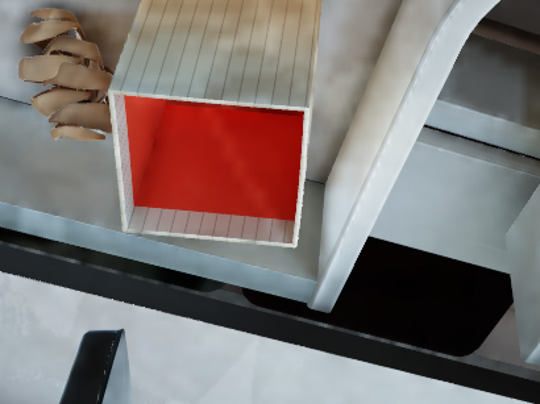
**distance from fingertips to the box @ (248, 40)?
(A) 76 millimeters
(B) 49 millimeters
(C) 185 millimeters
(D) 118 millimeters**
C

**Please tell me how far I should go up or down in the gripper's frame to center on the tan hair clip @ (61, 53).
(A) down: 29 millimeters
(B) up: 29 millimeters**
A

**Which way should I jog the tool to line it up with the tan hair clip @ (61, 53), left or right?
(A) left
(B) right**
A

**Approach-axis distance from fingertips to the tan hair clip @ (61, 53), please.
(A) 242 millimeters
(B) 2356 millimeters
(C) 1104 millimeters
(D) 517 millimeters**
A

